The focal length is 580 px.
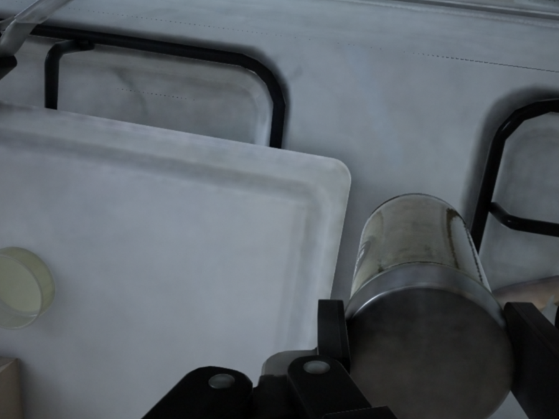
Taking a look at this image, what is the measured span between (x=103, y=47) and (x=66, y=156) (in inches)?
2.80

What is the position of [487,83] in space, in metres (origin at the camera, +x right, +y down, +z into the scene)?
(0.100, -0.061, 0.276)

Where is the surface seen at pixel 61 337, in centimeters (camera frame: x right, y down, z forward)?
(-11.8, 6.9, 31.3)

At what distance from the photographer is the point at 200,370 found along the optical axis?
11.3 cm

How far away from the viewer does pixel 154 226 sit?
0.930 ft

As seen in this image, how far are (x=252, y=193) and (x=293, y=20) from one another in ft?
0.294

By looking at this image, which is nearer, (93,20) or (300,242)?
(300,242)

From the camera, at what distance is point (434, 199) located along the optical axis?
21.8cm

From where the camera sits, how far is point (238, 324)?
11.45 inches

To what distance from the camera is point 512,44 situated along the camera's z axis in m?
0.270

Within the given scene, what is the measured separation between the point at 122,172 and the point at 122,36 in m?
0.077

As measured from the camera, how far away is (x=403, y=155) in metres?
0.293

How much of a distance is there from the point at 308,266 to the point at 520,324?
142 mm

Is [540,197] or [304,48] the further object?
[540,197]

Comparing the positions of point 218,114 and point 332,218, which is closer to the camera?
point 332,218

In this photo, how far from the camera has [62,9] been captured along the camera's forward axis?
30.3 cm

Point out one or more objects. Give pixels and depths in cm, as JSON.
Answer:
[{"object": "stove grate", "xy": [83, 42], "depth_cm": 30.5}, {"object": "shallow translucent container", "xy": [3, 280], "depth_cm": 30.8}]

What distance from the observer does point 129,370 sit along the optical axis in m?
0.311
